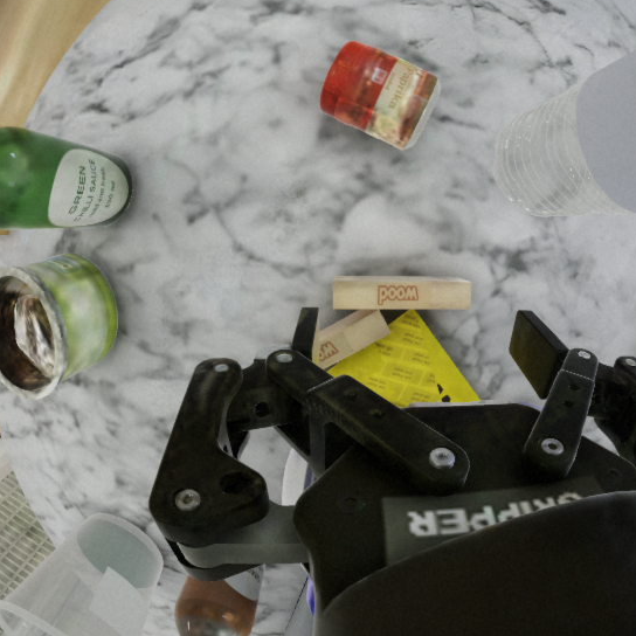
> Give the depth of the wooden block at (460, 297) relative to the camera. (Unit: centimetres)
19.3
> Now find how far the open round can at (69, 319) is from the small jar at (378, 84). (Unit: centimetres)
20.3
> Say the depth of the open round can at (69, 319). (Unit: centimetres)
18.4
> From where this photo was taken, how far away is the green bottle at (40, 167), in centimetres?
12.7
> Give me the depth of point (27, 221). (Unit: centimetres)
13.7
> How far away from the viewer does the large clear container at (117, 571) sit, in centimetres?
21.9
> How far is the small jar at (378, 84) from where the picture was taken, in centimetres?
15.4
